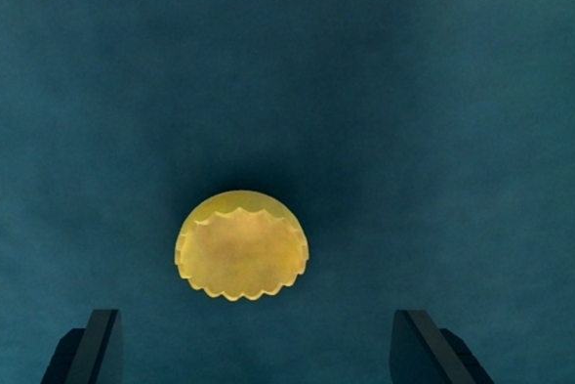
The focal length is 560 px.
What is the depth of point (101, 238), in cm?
21.9
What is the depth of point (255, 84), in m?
0.174
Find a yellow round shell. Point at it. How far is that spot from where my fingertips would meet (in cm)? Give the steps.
Where the fingertips would meet: at (256, 334), depth ≈ 15.5 cm
Yellow round shell: at (236, 243), depth ≈ 21.8 cm
Forward = object depth − fingertip depth = 21.8 − 15.5 = 6.3 cm
Right of the fingertips ≈ -0.3 cm
Down from the fingertips ≈ -1.7 cm
Distance = √(forward² + right² + down²) = √(6.3² + (-0.3)² + (-1.7)²) = 6.5 cm
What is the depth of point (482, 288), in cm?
23.9
